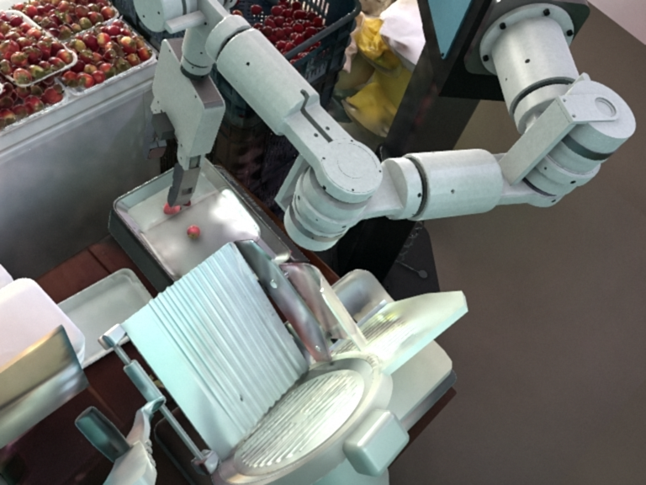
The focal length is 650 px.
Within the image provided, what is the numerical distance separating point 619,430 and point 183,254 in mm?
1710

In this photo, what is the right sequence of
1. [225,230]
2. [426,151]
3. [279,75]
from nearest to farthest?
1. [279,75]
2. [225,230]
3. [426,151]

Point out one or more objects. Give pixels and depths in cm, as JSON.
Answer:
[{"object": "strawberries", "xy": [106, 61], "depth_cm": 143.8}, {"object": "meat slicer", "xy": [288, 378], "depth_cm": 117.5}, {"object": "dark blue plastic crate", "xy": [334, 58], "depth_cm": 167.5}]

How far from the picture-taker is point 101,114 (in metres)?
1.50

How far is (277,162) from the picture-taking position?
6.187ft

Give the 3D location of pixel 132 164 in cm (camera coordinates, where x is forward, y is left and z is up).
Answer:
(173.7, 50.6, 20.7)

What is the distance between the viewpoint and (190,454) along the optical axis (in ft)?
3.82

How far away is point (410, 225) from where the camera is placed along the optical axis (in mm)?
1765

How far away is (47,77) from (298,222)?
76.7cm

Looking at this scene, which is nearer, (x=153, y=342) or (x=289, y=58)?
(x=153, y=342)

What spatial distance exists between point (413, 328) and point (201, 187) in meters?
0.59

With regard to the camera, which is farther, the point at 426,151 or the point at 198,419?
the point at 426,151

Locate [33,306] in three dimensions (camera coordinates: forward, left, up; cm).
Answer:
(97.7, 43.3, -9.5)

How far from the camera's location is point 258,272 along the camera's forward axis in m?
1.17

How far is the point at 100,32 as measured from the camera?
4.730ft

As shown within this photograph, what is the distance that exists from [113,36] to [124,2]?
0.733ft

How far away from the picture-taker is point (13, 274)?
1704 millimetres

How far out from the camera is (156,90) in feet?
3.66
